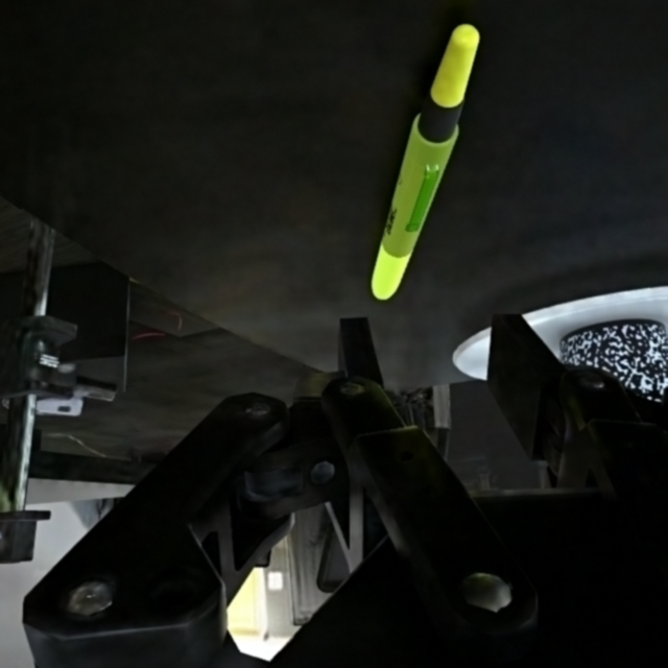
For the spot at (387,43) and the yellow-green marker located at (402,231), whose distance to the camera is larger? the yellow-green marker located at (402,231)
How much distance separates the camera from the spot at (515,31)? 15.2 cm
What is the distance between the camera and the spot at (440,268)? 28.9 cm
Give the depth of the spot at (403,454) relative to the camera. 9.8 cm
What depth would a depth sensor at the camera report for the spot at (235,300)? 31.5 cm
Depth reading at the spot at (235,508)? 12.8 cm
